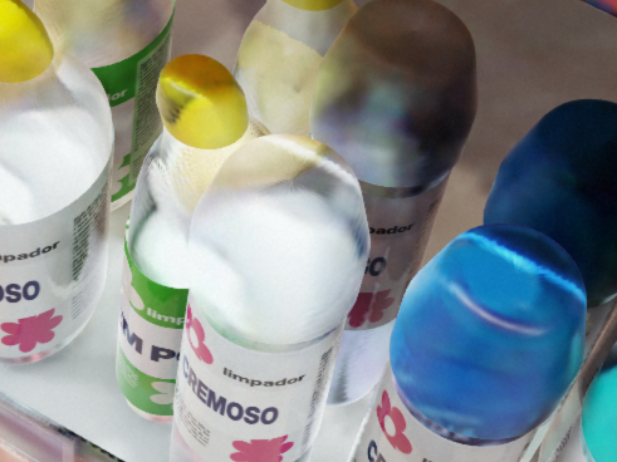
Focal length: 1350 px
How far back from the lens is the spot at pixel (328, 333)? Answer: About 41.7 centimetres from the camera.
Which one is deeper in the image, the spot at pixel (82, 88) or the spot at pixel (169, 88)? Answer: The spot at pixel (82, 88).
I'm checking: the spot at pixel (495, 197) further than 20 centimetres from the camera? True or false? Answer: true
